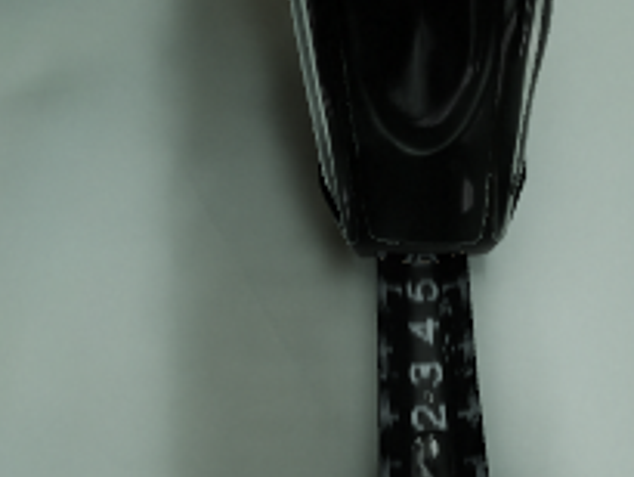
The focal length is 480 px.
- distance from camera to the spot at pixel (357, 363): 4.4 inches
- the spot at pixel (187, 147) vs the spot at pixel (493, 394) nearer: The spot at pixel (493, 394)
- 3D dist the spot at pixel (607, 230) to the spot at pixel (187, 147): 4.7 inches
